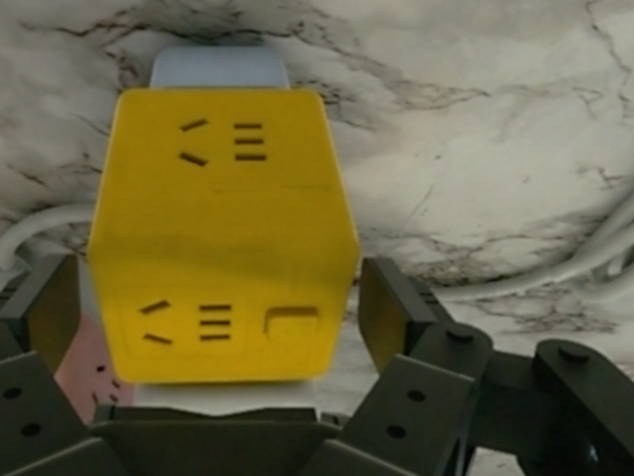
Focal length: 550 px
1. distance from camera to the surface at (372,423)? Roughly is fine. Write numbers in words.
Eight centimetres.
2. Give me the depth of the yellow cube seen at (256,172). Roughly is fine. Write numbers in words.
Thirteen centimetres.
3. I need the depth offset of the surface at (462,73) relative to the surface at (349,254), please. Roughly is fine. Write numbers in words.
Seven centimetres.
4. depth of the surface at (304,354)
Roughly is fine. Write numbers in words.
Fifteen centimetres.
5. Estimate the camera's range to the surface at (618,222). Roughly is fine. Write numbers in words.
Twenty-seven centimetres.
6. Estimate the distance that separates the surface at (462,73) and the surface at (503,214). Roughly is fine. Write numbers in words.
Nine centimetres.
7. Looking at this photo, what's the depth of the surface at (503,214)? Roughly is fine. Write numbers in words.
Twenty-six centimetres.
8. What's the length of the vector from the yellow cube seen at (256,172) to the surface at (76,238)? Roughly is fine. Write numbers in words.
Fourteen centimetres.
